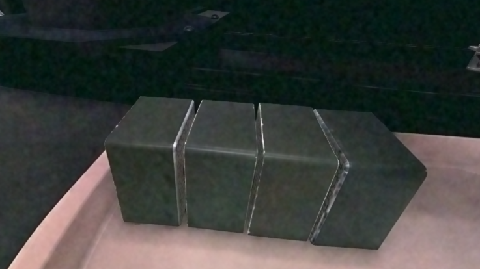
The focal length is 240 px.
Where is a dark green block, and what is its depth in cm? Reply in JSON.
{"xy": [221, 179], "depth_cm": 7.4}
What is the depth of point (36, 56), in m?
0.173
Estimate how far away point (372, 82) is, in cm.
18.5
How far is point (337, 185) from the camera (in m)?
0.069
